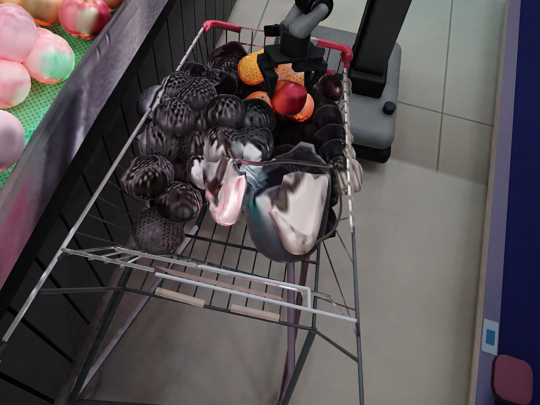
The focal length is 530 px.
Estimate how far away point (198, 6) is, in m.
1.609
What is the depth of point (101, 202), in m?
1.243
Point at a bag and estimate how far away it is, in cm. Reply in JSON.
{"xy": [272, 197], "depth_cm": 98.3}
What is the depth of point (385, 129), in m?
1.749
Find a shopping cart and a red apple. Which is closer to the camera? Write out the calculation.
Shopping cart: at (91, 378), depth: about 131.2 cm
Red apple: at (282, 98), depth: about 104.6 cm
Comparison: 104.6 < 131.2
Answer: red apple
